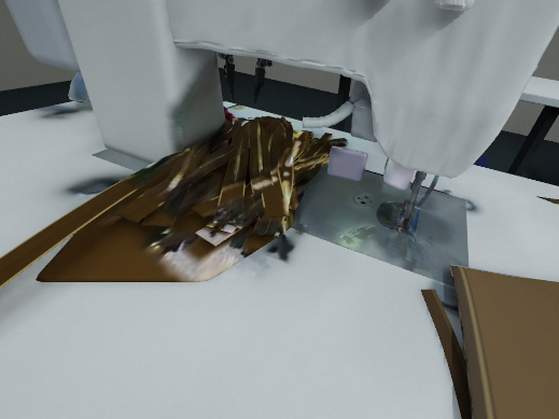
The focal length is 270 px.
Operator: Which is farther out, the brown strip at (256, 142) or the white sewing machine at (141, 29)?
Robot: brown strip
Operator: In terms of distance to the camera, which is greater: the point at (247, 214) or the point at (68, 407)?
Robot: point at (247, 214)
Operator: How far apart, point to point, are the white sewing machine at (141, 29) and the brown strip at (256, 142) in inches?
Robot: 7.0
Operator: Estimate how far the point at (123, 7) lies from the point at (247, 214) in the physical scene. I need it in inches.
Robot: 9.6
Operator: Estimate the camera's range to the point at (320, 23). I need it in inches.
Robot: 8.4
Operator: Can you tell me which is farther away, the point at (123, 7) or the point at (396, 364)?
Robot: point at (123, 7)
